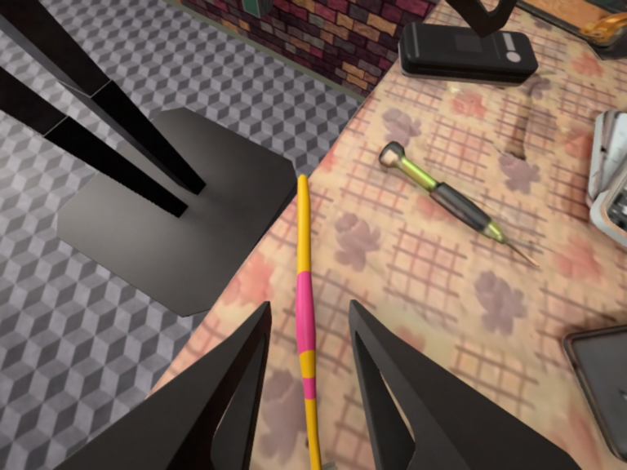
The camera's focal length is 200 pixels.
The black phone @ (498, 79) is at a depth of 0.185 m.
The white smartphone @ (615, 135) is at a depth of 0.169 m.
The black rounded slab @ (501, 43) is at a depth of 0.183 m.
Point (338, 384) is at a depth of 0.116 m.
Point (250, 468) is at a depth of 0.104 m.
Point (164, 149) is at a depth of 0.496 m.
